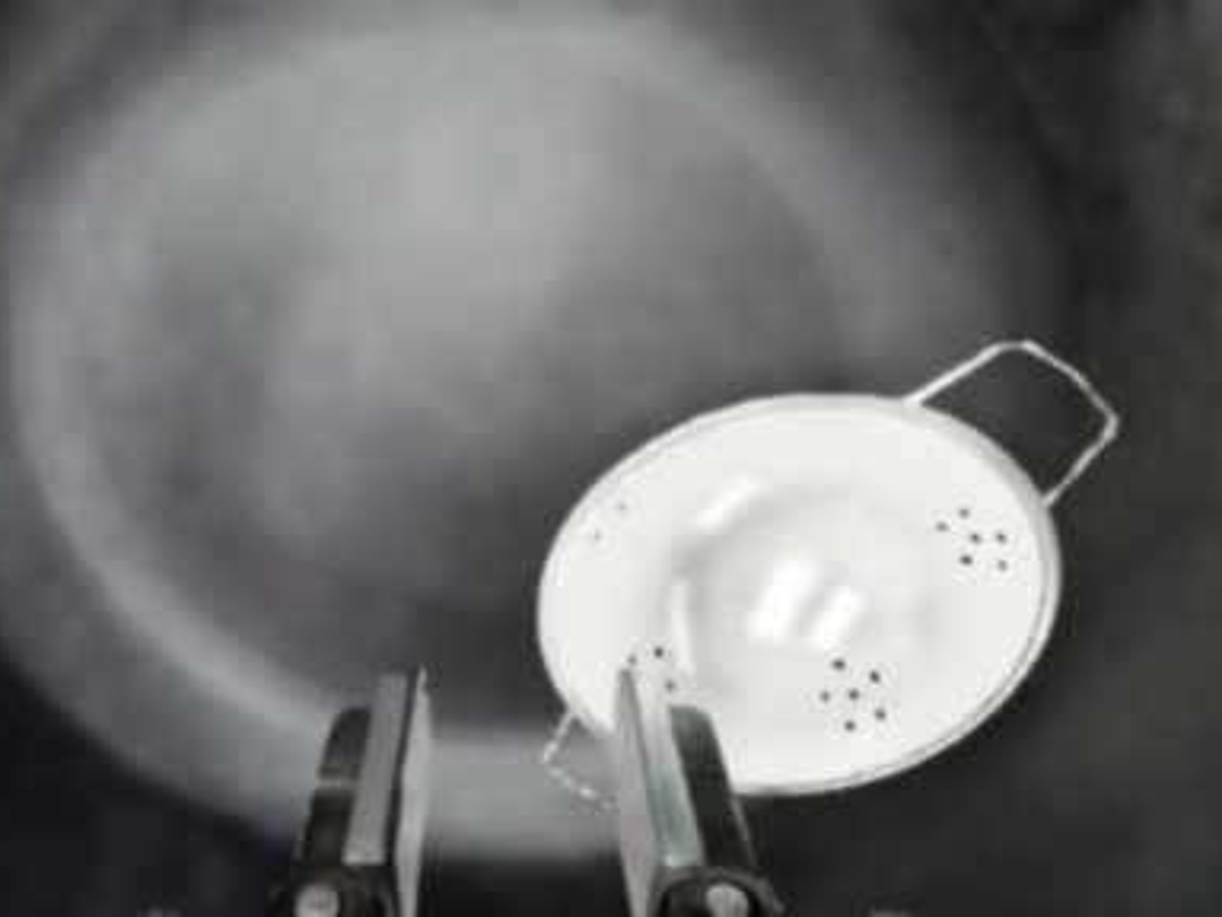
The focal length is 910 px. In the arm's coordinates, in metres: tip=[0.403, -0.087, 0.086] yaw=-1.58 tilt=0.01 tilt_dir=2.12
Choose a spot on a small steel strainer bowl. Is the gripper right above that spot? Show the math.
Small steel strainer bowl: at (765, 609)
Going straight down, the gripper lands at: (523, 488)
Error right in the image ~ 0.057 m
Error up in the image ~ -0.027 m
Image right, in the arm's axes = (cos(yaw), sin(yaw)) = (cos(-1.58), sin(-1.58)) = (-0.009, -1.000)
Image up, in the arm's axes = (-sin(yaw), cos(yaw)) = (1.000, -0.009)
Move = error right * image right + error up * image up = 0.057 * (-0.009, -1.000) + (-0.027) * (1.000, -0.009) = (-0.028, -0.057) m
Goal = tip + move = (0.403, -0.087) + (-0.028, -0.057) = (0.375, -0.144) m
Length of the move = sqrt((-0.028)**2 + (-0.057)**2) = 0.064 m
Lined up (within 0.02 m)? 0.064 >= 0.02, so no
